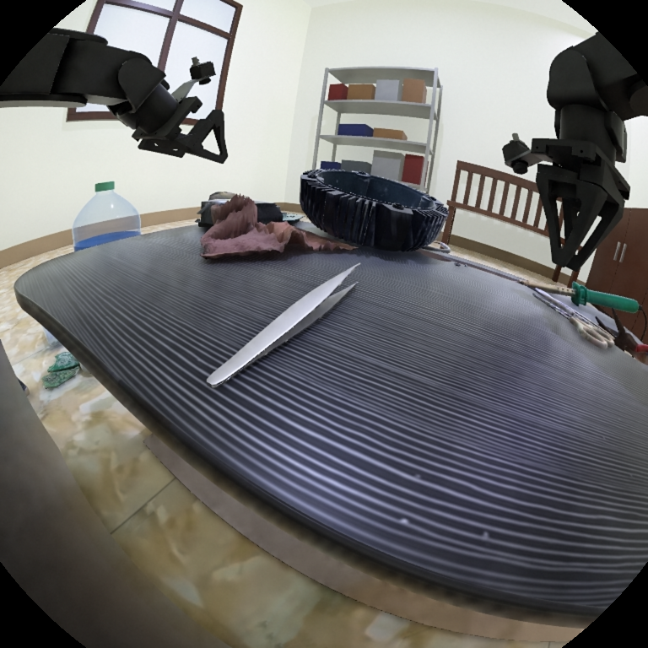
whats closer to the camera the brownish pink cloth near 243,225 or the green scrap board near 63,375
the brownish pink cloth
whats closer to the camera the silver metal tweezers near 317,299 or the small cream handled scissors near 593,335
the silver metal tweezers
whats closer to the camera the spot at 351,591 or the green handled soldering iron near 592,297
the spot at 351,591
